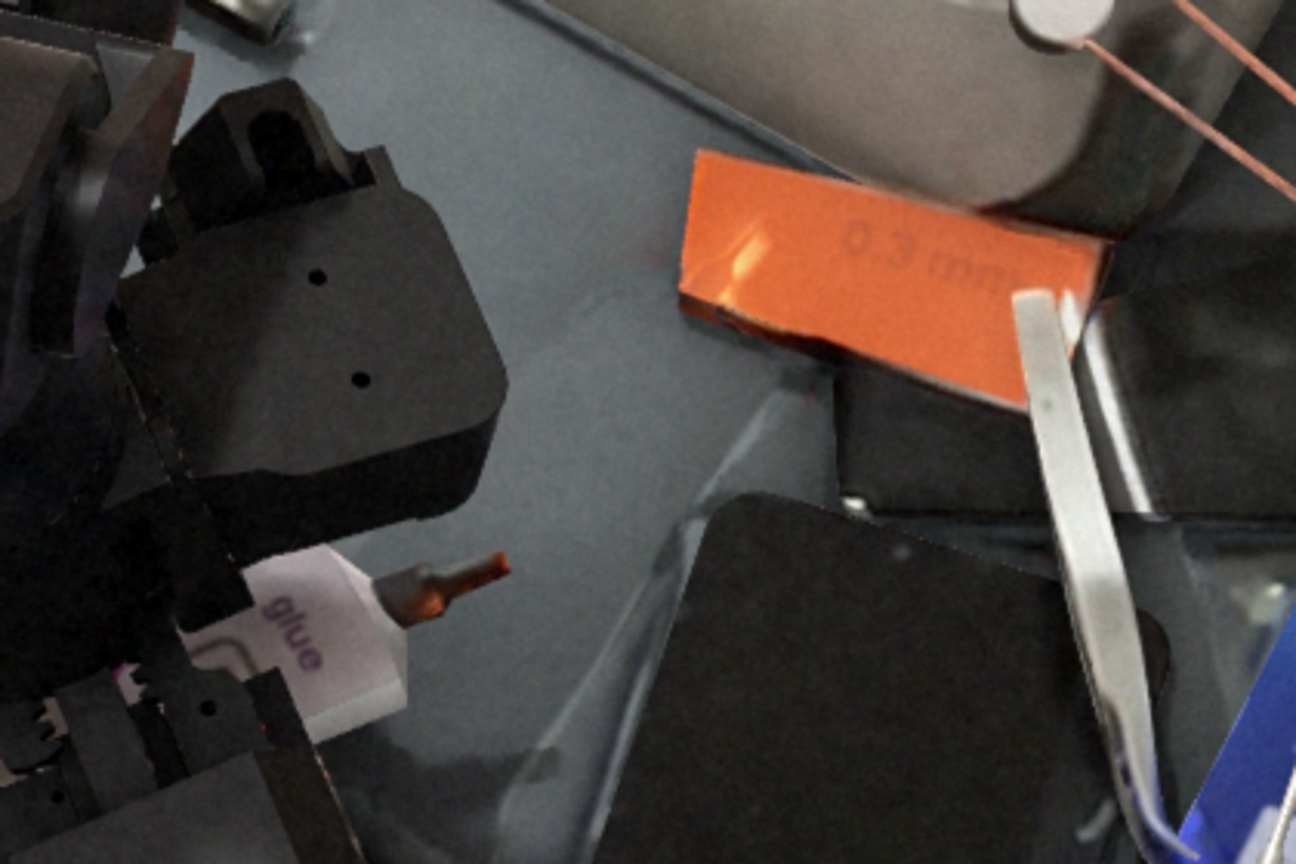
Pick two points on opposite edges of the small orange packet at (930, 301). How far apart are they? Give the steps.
Real span ≈ 7.3 cm
Edge pixels: (685, 242), (1082, 338)
Span in pixels = sqrt((1082 - 685)^2 + (338 - 242)^2) = 408 px
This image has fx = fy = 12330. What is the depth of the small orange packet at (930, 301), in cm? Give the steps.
Depth = focal length * real span / span in pixels = 12330 * 7.3 / 408 = 220.6 cm
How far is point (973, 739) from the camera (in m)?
2.180
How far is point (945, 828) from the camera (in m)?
2.172
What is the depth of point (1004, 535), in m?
2.203
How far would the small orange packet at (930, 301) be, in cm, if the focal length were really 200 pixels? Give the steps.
Depth = focal length * real span / span in pixels = 200 * 7.3 / 408 = 3.6 cm
